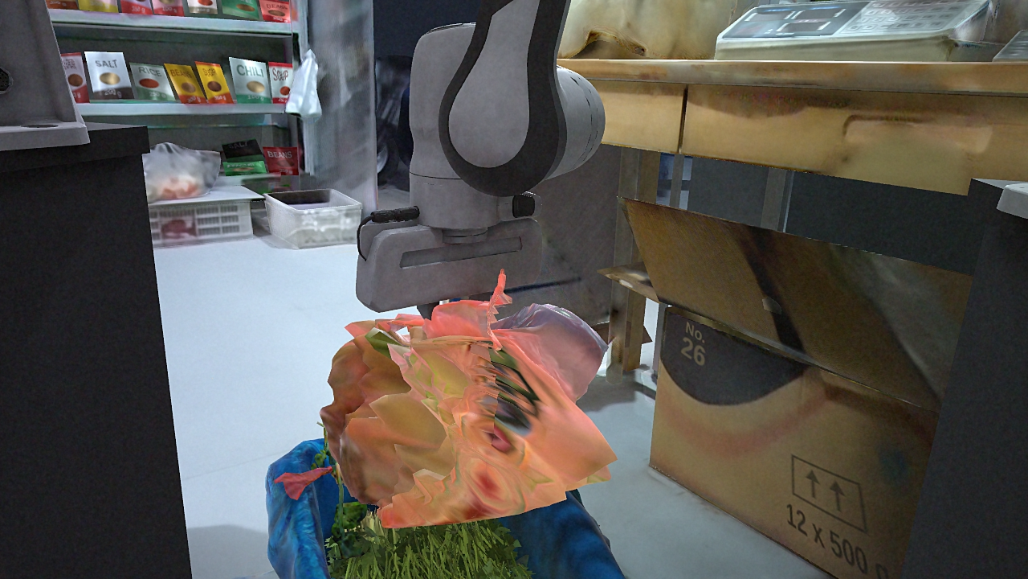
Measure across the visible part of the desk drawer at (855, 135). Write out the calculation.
Physical span ≈ 8.6 cm
Endpoints: (854, 179), (857, 90)
Span in the image = sqrt((857 - 854)^2 + (179 - 90)^2) = 89 px
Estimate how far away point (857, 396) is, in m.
0.952
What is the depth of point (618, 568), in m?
0.718
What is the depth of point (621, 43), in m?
1.002
